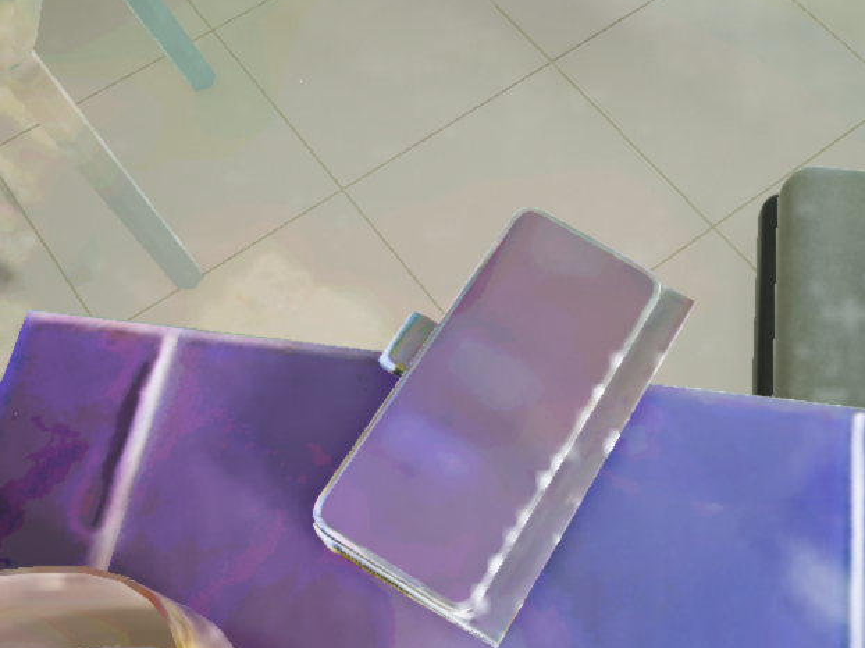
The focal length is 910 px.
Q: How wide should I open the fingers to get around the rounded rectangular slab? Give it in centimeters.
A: 10.2
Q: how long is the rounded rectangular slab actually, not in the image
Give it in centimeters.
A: 16.7
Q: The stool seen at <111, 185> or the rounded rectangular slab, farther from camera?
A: stool
